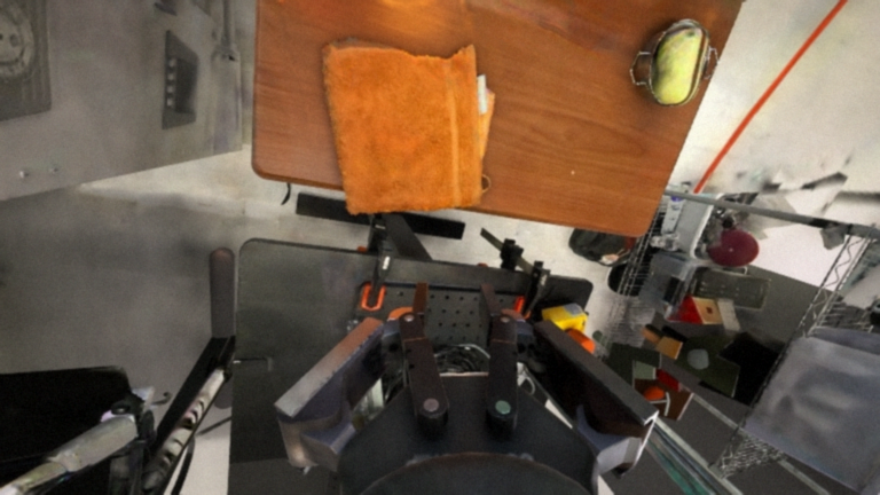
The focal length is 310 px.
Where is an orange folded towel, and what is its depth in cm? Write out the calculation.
Position in the image: (384, 135)
Edges: (331, 127), (490, 119)
Size in pixels = sqrt((490 - 331)^2 + (127 - 119)^2) = 159 px
Physical size: about 18.9 cm
Depth = focal length * physical size / size in pixels = 310 * 18.9 / 159 = 36.8 cm
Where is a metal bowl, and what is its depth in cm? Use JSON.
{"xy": [643, 88], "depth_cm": 42.6}
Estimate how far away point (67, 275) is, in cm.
93.7
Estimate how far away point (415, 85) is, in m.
0.35
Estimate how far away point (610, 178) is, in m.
0.48
